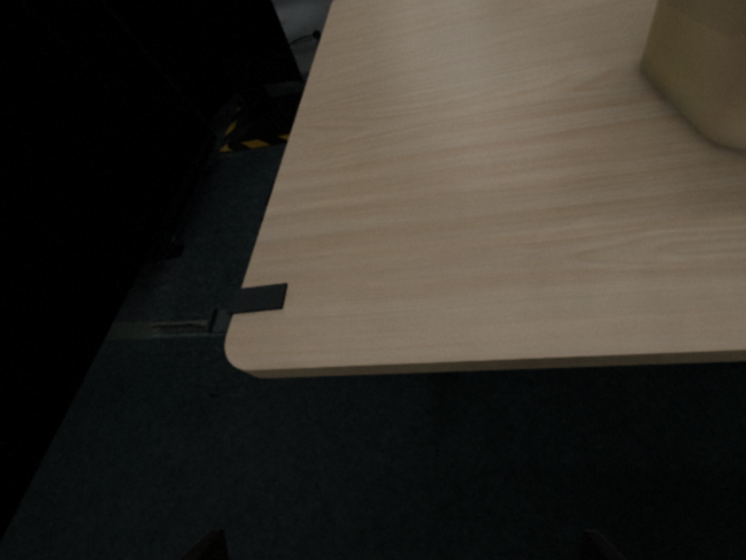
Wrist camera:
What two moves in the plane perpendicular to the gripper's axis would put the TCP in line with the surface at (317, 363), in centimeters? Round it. The sideways and vertical offset from the gripper's axis to the surface at (317, 363) is 6 centimetres to the left and 3 centimetres down.
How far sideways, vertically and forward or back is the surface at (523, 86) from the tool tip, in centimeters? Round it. Your fingertips get to the surface at (523, 86) if you move the hand 11 centimetres to the right, 16 centimetres up and 30 centimetres forward.
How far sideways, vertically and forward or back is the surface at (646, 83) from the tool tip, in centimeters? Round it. Your fingertips get to the surface at (646, 83) if you move the hand 21 centimetres to the right, 16 centimetres up and 27 centimetres forward.
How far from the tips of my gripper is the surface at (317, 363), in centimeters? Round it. The separation between the fingertips and the surface at (317, 363) measures 15 centimetres.
